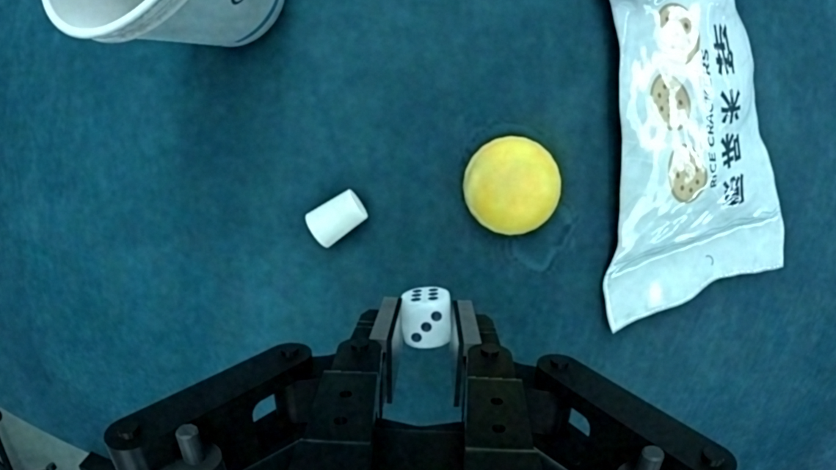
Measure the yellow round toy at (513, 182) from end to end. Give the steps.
Actual span ≈ 4.6 cm
Endpoints: (490, 229), (534, 141)
Span in the image = √((534 − 490)² + (229 − 141)²) = 98 px
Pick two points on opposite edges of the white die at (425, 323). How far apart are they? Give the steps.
Actual span ≈ 2.2 cm
Endpoints: (424, 287), (427, 348)
Span in the image = √((427 − 424)² + (348 − 287)²) = 61 px
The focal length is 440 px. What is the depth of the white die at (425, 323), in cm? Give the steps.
Depth = focal length × actual span ÷ span in the image = 440 × 2.2 ÷ 61 = 15.9 cm
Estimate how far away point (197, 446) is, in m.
0.07
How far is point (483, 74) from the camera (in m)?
0.19
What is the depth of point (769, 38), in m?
0.18
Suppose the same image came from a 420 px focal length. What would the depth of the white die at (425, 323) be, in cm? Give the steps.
Depth = focal length × actual span ÷ span in the image = 420 × 2.2 ÷ 61 = 15.1 cm
